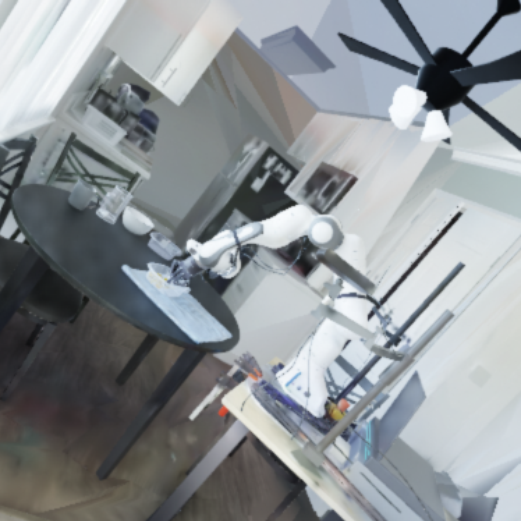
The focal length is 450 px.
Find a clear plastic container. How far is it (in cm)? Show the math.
Pixel: (176, 291)
Edges: (147, 263), (179, 295)
Apparent size = √((179 - 147)² + (295 - 263)²) = 45 px
Actual size ≈ 17.5 cm
Distance = focal length × actual size / apparent size = 450 × 17.5 / 45 = 175.0 cm
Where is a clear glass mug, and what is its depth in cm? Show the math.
Pixel: (116, 201)
Edges: (103, 219), (123, 189)
Apparent size = √((123 - 103)² + (219 - 189)²) = 36 px
Actual size ≈ 17.5 cm
Distance = focal length × actual size / apparent size = 450 × 17.5 / 36 = 218.8 cm
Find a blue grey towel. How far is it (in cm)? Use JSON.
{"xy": [199, 321], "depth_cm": 180.4}
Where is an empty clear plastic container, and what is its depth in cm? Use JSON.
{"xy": [156, 244], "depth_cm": 219.3}
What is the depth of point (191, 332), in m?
1.636
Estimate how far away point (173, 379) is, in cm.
173.5
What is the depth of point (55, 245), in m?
1.500
